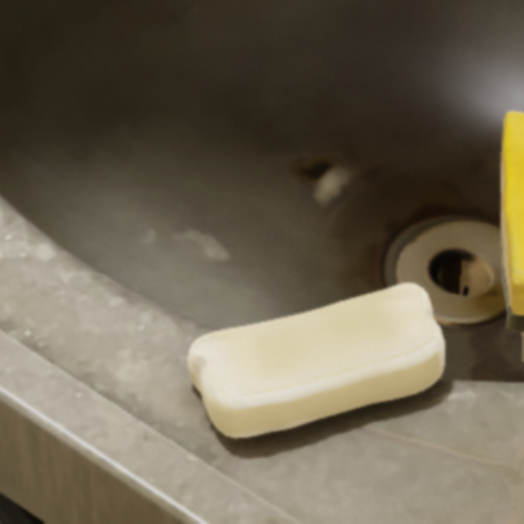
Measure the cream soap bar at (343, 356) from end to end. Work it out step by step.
Physical span ~ 8.6 cm
Opposite edges: (201, 393), (441, 331)
Span in pixels = sqrt((441 - 201)**2 + (393 - 331)**2) = 248 px
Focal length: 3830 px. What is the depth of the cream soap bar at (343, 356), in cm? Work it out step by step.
Distance = focal length * physical span / span in pixels = 3830 * 8.6 / 248 = 132.8 cm
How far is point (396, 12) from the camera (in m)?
1.695
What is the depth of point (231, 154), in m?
1.659
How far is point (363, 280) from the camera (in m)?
1.629
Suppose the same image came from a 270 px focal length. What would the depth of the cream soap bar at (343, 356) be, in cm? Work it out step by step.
Distance = focal length * physical span / span in pixels = 270 * 8.6 / 248 = 9.4 cm
